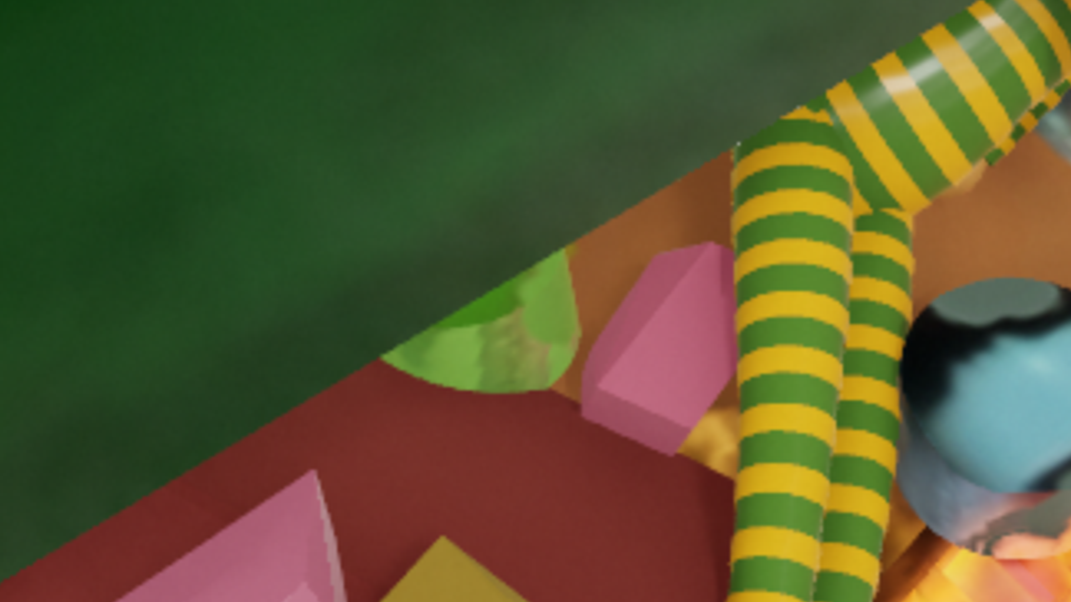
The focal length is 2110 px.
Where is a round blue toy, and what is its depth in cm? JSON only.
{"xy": [1052, 461], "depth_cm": 35.4}
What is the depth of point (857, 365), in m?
0.368
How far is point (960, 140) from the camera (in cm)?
37.5
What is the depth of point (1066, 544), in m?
0.368
